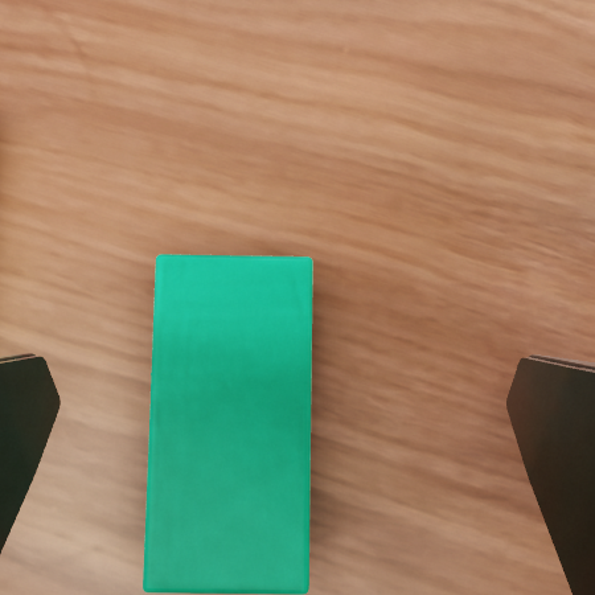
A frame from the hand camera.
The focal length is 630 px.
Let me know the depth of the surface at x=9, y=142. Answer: 149 mm
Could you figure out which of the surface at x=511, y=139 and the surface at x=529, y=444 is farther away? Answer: The surface at x=511, y=139
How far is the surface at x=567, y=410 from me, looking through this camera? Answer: 81 mm
